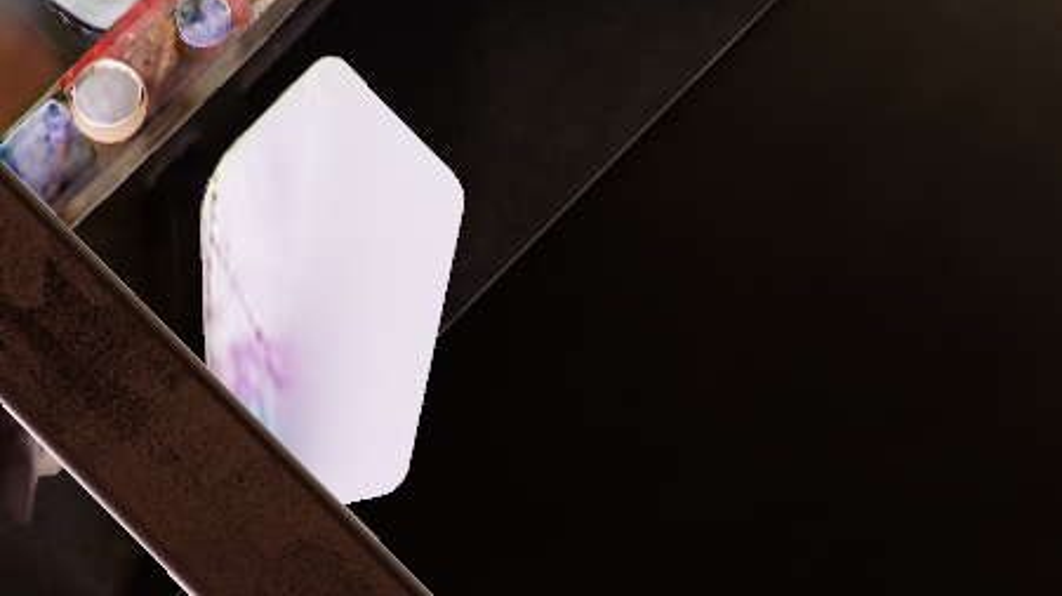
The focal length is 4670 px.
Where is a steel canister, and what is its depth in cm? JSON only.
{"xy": [213, 17], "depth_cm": 446.9}
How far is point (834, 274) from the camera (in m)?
4.565
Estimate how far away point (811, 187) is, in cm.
457.4
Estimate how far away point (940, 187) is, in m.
4.582
